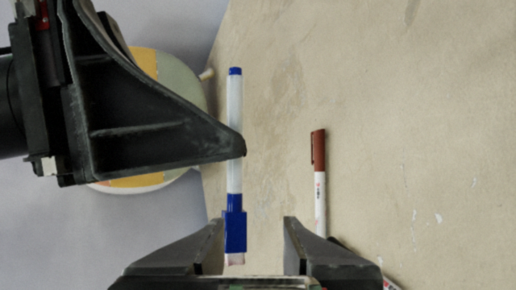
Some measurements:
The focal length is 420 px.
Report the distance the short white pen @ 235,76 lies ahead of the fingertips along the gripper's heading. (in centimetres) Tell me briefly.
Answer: Close to 3.8 cm.
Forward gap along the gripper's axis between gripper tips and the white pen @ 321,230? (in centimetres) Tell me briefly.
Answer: Around 19.4 cm to go.
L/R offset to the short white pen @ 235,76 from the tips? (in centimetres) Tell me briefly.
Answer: Something like 1.0 cm left.
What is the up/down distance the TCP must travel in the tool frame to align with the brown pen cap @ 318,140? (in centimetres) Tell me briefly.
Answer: 4.4 cm up in the wrist view.
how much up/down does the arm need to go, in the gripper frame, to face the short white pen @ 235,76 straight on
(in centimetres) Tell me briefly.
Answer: Offset is 8.6 cm up.
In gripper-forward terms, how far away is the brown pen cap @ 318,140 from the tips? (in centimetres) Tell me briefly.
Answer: I'd say 20.3 cm.
